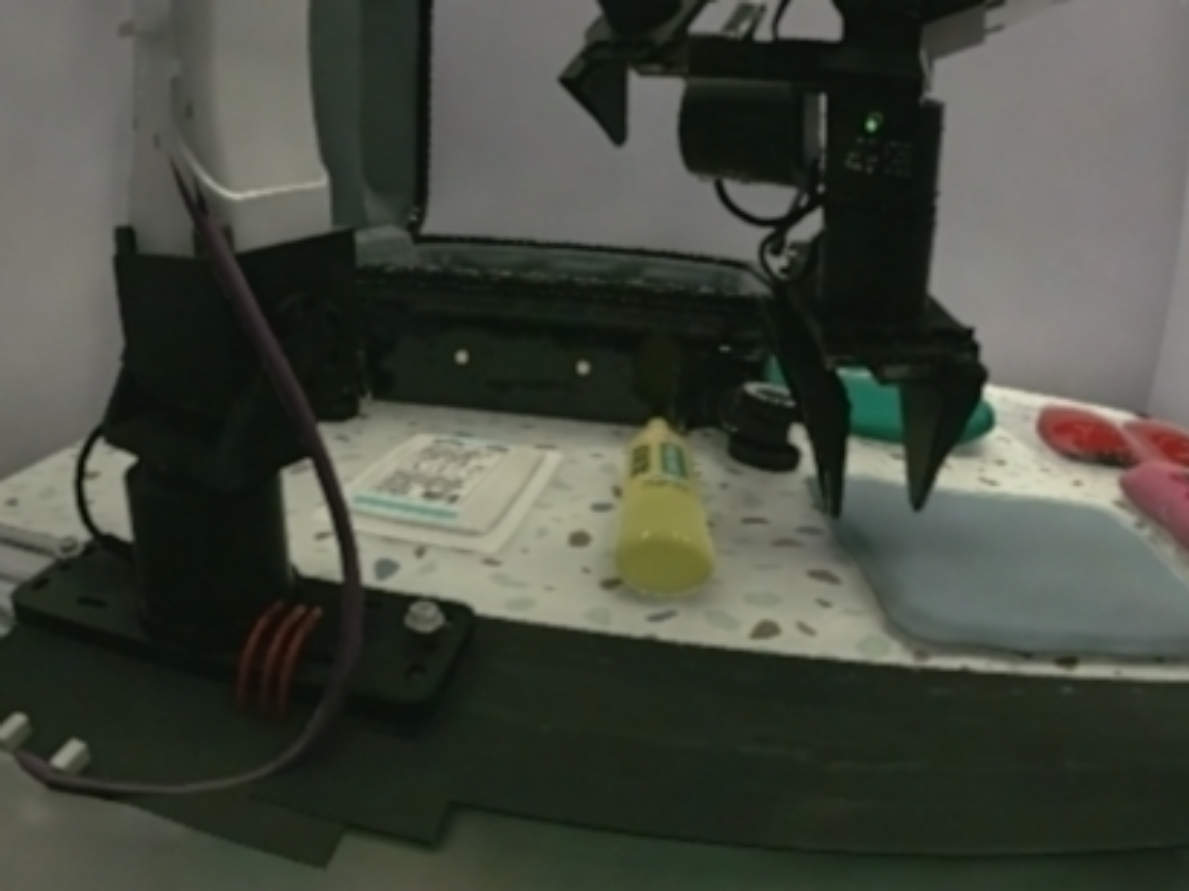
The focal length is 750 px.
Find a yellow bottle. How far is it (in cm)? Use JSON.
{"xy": [649, 539], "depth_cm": 32.7}
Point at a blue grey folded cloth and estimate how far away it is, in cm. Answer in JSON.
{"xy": [990, 559], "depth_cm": 37.7}
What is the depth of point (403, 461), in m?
0.44
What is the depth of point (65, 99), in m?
0.42
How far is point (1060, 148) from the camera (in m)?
0.80
